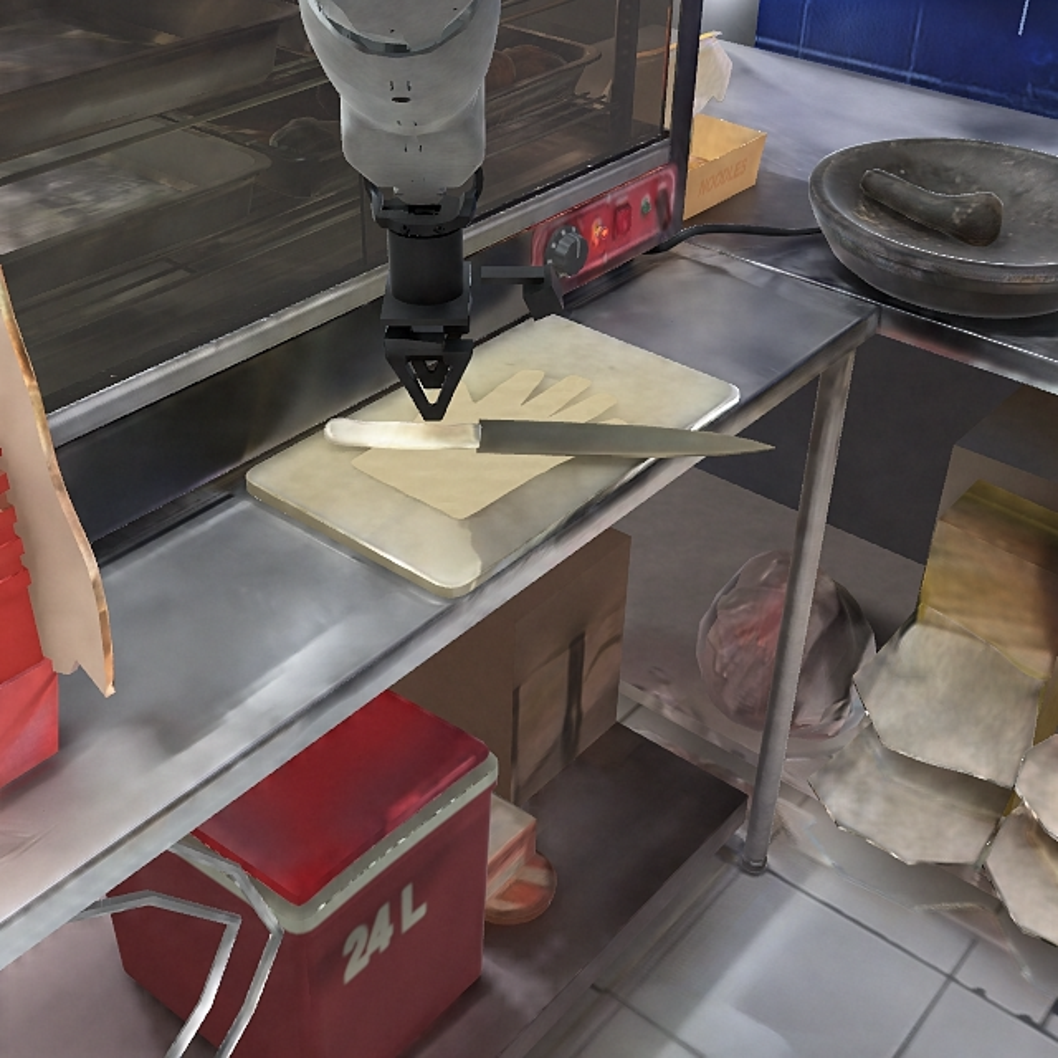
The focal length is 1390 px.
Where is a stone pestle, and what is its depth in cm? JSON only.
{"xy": [966, 225], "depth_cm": 146.6}
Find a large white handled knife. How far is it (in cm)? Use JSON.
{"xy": [387, 432], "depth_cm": 115.0}
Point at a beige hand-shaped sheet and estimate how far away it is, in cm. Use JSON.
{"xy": [445, 488], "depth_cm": 111.1}
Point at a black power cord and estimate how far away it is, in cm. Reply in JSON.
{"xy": [683, 237], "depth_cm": 147.9}
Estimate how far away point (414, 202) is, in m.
1.011
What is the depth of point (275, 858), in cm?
124.8
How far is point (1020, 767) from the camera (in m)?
1.725
